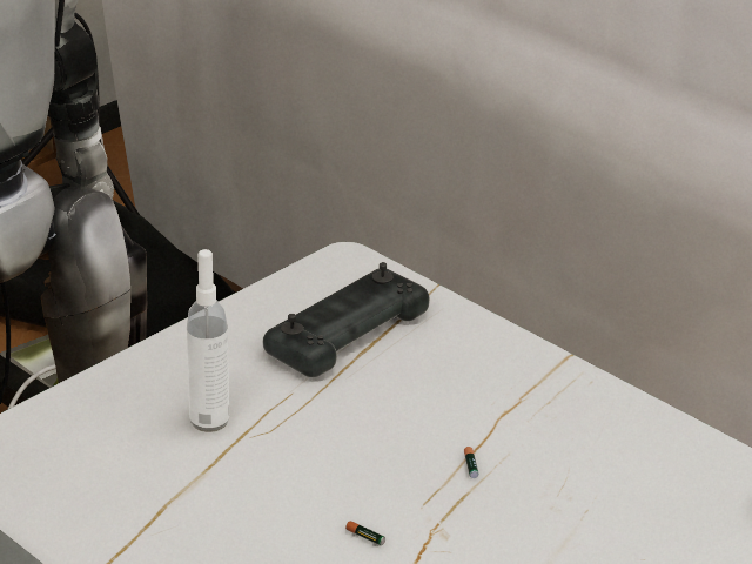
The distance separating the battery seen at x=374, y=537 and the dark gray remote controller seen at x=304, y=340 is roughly 0.32 m.
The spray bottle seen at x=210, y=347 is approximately 0.04 m in width.
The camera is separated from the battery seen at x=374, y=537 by 1.91 m.
